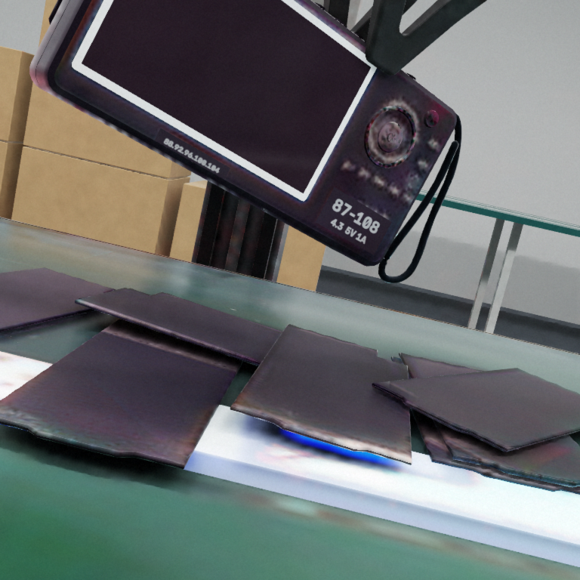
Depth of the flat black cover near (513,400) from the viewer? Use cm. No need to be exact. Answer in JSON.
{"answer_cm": 36}

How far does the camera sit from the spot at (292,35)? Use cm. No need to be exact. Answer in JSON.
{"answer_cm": 29}

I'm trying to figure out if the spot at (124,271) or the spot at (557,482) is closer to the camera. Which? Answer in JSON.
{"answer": "spot at (557,482)"}

